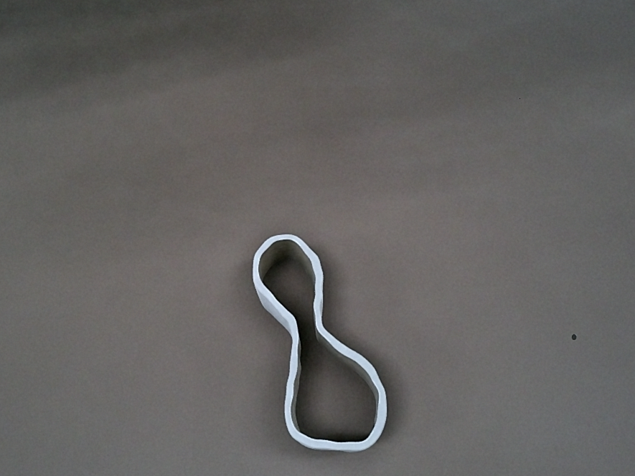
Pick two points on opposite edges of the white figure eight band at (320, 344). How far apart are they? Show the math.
Actual span ≈ 6.4 cm
Opposite edges: (296, 235), (345, 451)
Apparent span = √((345 − 296)² + (451 − 235)²) = 221 px
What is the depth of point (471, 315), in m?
0.137
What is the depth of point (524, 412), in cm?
12.2
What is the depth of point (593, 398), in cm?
12.2
